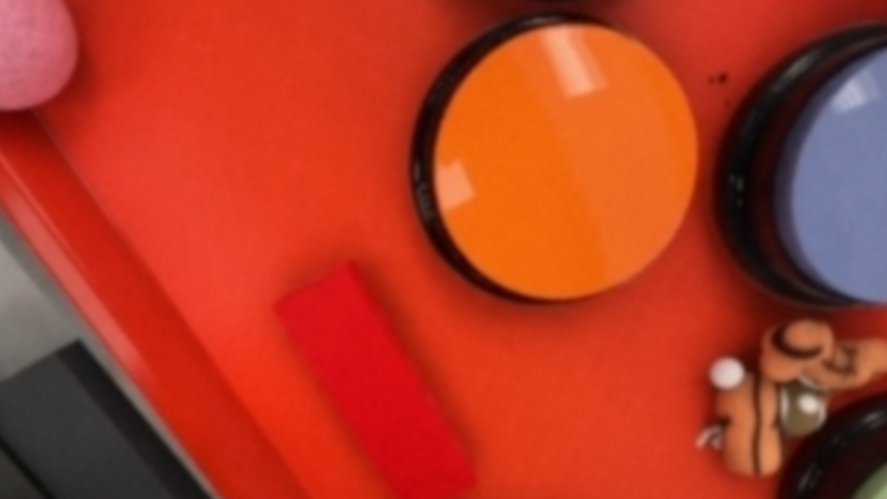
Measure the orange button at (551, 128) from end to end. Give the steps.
True size ≈ 7.7 cm
Endpoints: (551, 11), (551, 305)
Size in pixels = 305 − 11 = 294 px
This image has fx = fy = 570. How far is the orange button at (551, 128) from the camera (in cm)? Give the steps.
Distance = focal length × true size / size in pixels = 570 × 7.7 / 294 = 14.9 cm
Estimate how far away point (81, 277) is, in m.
0.177
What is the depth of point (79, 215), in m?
0.178
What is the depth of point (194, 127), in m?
0.177
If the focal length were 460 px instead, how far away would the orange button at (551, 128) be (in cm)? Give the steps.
Distance = focal length × true size / size in pixels = 460 × 7.7 / 294 = 12.0 cm
